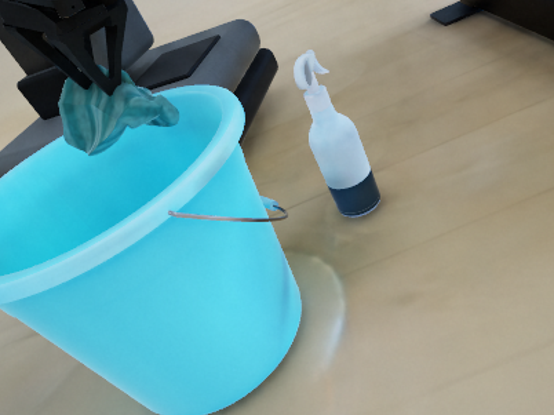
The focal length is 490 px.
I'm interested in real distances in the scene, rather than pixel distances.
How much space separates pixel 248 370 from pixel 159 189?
0.913 ft

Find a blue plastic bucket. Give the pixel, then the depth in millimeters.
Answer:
[193, 232], 437 millimeters

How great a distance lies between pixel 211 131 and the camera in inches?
23.57

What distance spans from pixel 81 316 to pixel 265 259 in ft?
0.596

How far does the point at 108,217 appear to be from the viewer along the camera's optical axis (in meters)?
0.673

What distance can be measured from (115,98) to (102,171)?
22.0 centimetres

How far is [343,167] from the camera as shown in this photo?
2.196 feet

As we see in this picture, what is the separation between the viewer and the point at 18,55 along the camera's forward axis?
3.331 feet

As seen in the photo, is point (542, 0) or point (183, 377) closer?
point (183, 377)

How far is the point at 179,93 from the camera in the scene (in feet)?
1.956

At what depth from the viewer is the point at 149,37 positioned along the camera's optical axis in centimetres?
104.2

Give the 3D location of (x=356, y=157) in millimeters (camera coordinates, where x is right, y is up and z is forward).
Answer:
(110, 68, 669)

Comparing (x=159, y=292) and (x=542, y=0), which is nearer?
(x=159, y=292)

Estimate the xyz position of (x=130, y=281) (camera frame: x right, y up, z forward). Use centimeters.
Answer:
(-12.0, -6.2, 42.2)

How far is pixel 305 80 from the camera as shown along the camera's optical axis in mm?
612

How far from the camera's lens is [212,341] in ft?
1.625

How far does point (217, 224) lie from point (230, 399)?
217mm

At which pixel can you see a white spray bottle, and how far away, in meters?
(331,141), 0.649 meters

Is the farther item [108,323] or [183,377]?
[183,377]
